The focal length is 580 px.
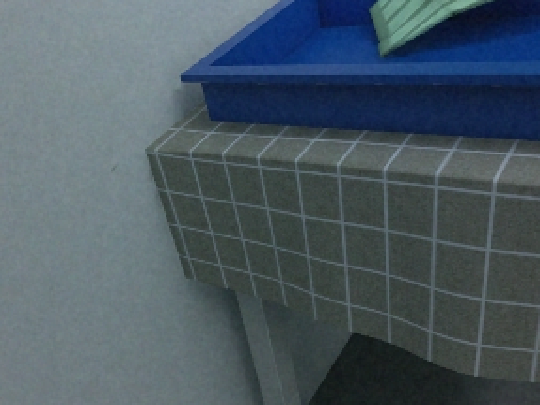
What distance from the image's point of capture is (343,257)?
0.568 meters

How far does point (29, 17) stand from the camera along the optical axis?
0.472 m

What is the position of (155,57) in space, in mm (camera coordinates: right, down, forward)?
(-126, -153, 616)

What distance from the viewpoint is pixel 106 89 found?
1.836ft

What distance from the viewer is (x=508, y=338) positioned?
1.712 feet

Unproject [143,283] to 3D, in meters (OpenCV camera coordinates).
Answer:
(-0.149, 0.093, 0.649)

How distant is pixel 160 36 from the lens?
24.37 inches

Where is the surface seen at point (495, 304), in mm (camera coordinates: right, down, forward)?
(173, 84, 510)

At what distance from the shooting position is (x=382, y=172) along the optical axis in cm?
50.3

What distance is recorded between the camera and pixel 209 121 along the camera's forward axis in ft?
2.110

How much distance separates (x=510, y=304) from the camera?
505 mm

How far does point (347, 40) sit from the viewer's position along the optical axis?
2.457 feet
